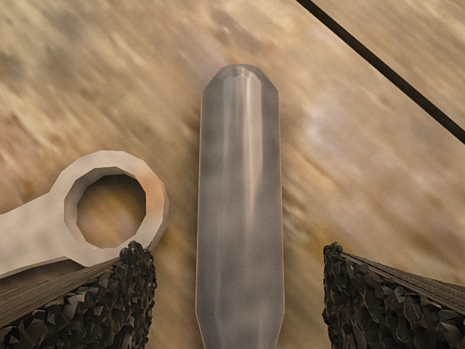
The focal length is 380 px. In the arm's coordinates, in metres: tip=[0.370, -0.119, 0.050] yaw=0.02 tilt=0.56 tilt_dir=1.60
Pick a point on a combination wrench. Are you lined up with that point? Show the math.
Combination wrench: at (25, 242)
Spot straight below the gripper: (236, 271)
Offset right in the picture ≈ -0.061 m
Offset up in the picture ≈ 0.008 m
Picture right, in the arm's axes = (cos(yaw), sin(yaw)) = (cos(0.02), sin(0.02)) = (1.000, 0.020)
Picture up, in the arm's axes = (-sin(yaw), cos(yaw)) = (-0.020, 1.000)
Move = offset right × picture right + offset up × picture up = -0.061 × (1.000, 0.020) + 0.008 × (-0.020, 1.000) = (-0.061, 0.007) m
New position = tip + move = (0.370, -0.119) + (-0.061, 0.007) = (0.309, -0.112) m
Length of the move = √((-0.061)² + 0.007²) = 0.061 m
Lined up (within 0.02 m)? 0.061 ≥ 0.02, so no
